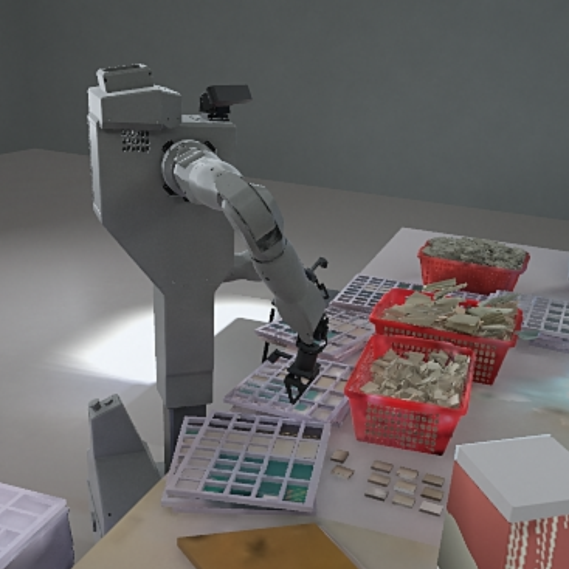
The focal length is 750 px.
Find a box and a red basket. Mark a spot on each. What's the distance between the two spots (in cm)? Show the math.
Box: at (518, 510), depth: about 131.9 cm
Red basket: at (500, 352), depth: about 250.1 cm
Offset across the image: about 39.5 cm
Depth offset = 250.1 - 131.9 = 118.2 cm
Distance = sqrt(offset across the image^2 + depth offset^2) = sqrt(39.5^2 + 118.2^2) = 124.6 cm
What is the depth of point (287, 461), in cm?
195.8
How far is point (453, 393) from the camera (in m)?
2.16
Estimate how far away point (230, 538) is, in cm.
167.3
